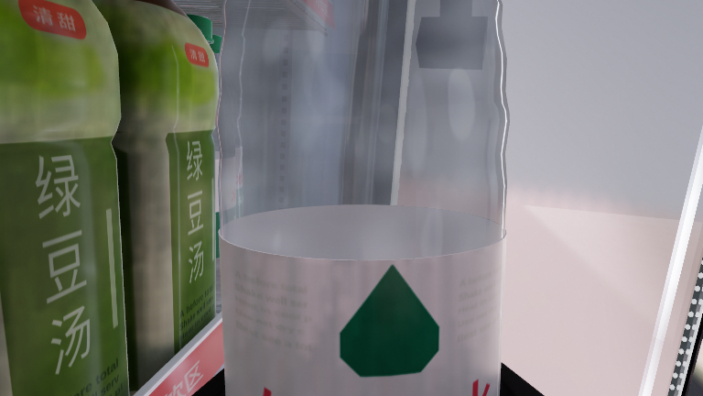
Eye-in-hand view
point (284, 335) camera distance ... 0.068 m
Euclidean point (135, 294)–point (284, 335) ... 0.180 m
spatial distance point (125, 192) to point (16, 377) ... 0.089 m
